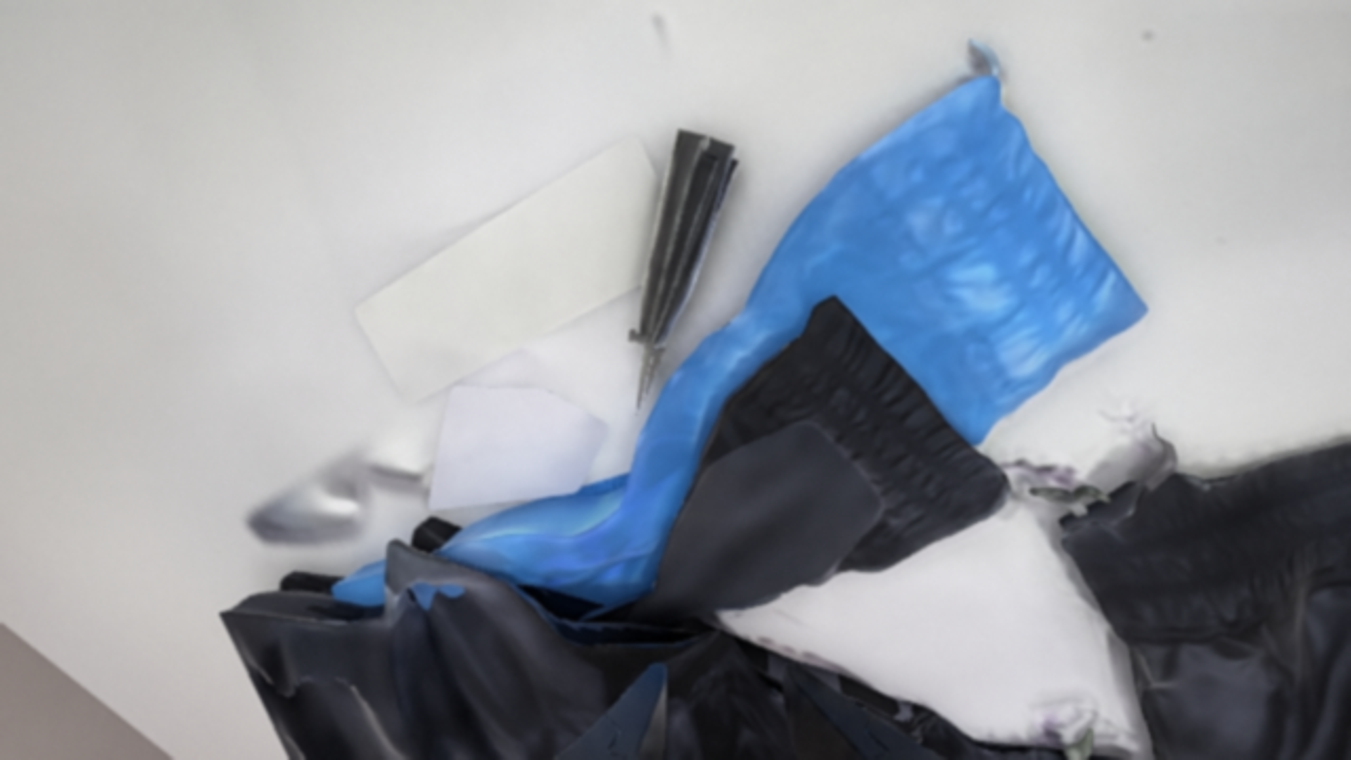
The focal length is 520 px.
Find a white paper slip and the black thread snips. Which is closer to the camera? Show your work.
White paper slip: at (556, 273), depth ≈ 22.5 cm
Black thread snips: at (682, 207), depth ≈ 19.2 cm
Depths: 19.2 < 22.5
Closer: black thread snips
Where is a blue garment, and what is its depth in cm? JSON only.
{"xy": [889, 226], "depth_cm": 18.2}
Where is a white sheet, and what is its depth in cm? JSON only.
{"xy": [526, 450], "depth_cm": 25.0}
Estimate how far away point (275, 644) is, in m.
0.26
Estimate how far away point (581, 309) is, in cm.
22.7
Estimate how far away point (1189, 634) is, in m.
0.20
